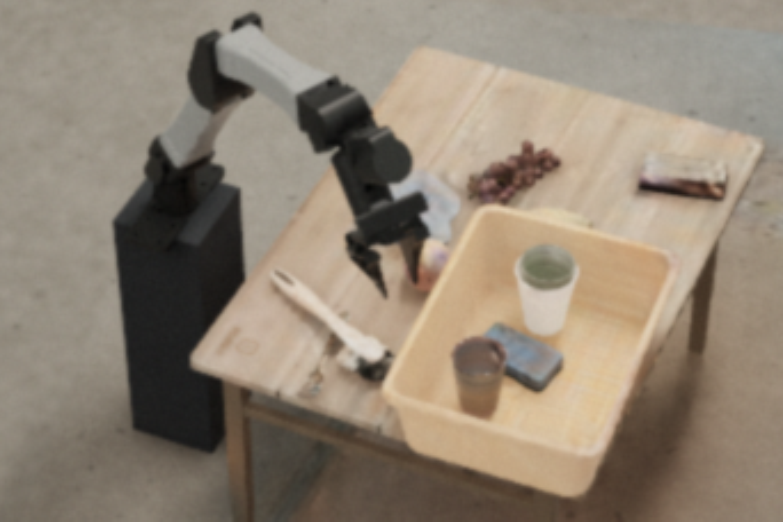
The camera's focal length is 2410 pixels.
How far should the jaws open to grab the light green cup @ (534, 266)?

0.08 m.

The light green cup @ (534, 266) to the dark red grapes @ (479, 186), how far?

0.25 m.

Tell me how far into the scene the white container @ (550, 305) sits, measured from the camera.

3.32 m.

